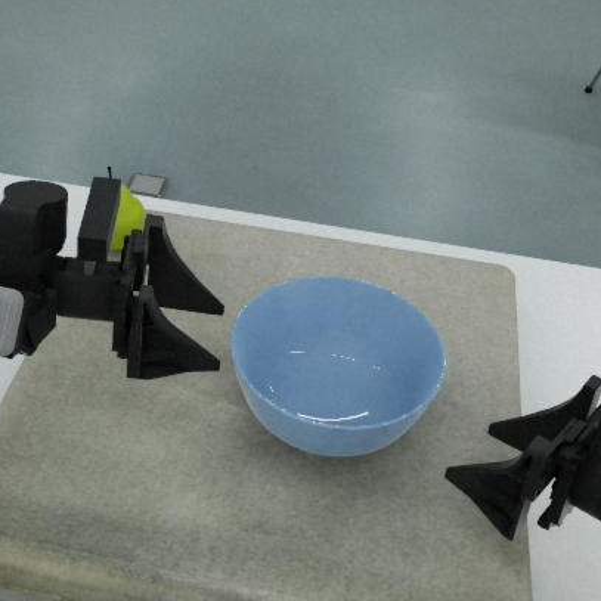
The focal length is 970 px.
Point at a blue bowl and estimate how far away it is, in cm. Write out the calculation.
Pixel: (322, 400)
Edge pixels: (233, 366), (445, 366)
Size in pixels = 445 - 233 = 212 px
Physical size ~ 19.7 cm
Distance = focal length * physical size / size in pixels = 970 * 19.7 / 212 = 90.1 cm
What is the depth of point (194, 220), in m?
1.182
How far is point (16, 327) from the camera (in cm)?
80.0
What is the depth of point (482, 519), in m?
0.861
